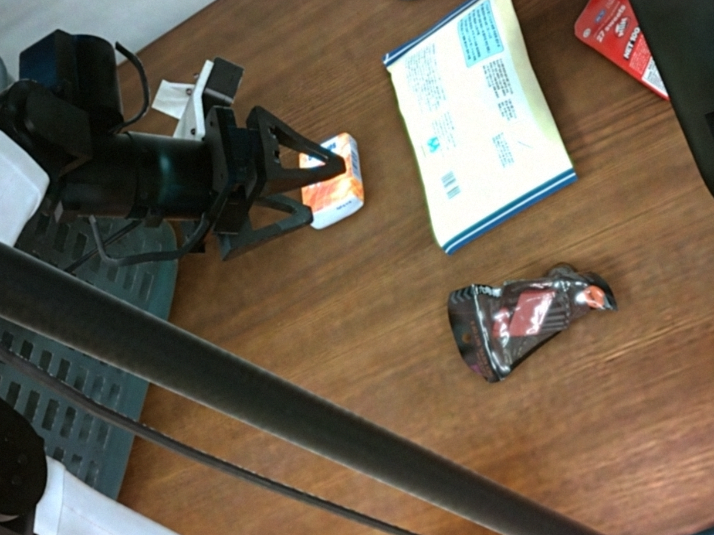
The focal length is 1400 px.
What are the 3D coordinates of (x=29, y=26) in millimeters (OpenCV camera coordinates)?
(-347, -256, 1482)

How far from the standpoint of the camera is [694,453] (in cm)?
94.7

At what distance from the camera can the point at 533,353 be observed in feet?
3.47

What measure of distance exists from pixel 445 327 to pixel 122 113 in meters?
0.31

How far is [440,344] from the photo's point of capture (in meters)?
1.12

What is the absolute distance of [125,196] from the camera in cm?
95.6

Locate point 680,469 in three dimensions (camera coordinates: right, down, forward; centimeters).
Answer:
(21.9, 13.7, 94.9)

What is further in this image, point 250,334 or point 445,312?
point 250,334

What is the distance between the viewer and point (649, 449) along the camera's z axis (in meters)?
0.97

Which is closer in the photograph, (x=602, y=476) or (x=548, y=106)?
(x=602, y=476)

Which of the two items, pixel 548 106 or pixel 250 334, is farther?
pixel 250 334

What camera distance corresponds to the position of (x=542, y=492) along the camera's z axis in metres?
1.01

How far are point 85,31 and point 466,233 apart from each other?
57.3cm

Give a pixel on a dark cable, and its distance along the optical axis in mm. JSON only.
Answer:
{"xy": [163, 438], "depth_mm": 563}

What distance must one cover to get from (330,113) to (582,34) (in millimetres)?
268

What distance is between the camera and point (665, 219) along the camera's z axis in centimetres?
103.4

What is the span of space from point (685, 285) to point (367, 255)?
0.998 feet

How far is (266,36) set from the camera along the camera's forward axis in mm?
1406
